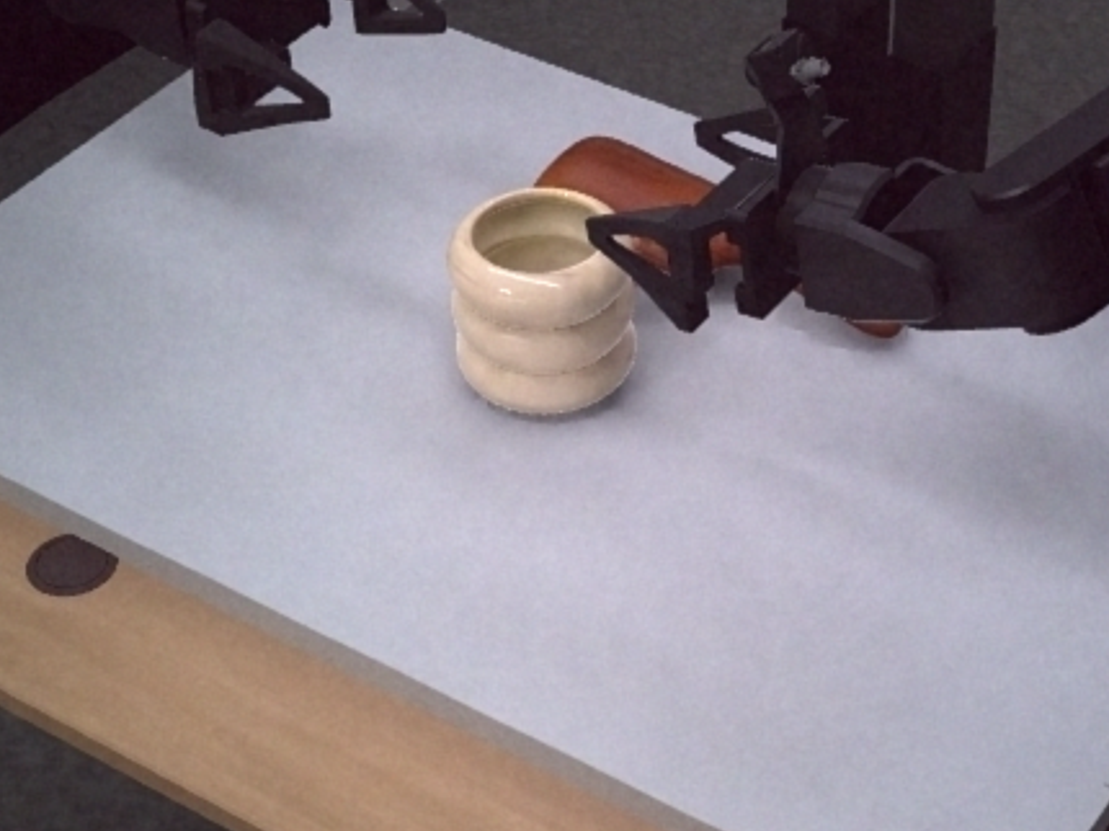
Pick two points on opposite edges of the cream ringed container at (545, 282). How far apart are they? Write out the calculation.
Physical size ≈ 12.8 cm
Opposite edges: (530, 188), (555, 412)
Size in pixels = √((555 − 530)² + (412 − 188)²) = 225 px
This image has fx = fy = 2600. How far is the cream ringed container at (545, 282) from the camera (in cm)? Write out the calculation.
Distance = focal length × physical size / size in pixels = 2600 × 12.8 / 225 = 147.9 cm
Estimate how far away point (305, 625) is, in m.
1.355
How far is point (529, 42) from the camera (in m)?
3.079
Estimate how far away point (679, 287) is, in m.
1.300
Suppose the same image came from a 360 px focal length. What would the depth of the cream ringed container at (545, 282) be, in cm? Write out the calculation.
Distance = focal length × physical size / size in pixels = 360 × 12.8 / 225 = 20.5 cm
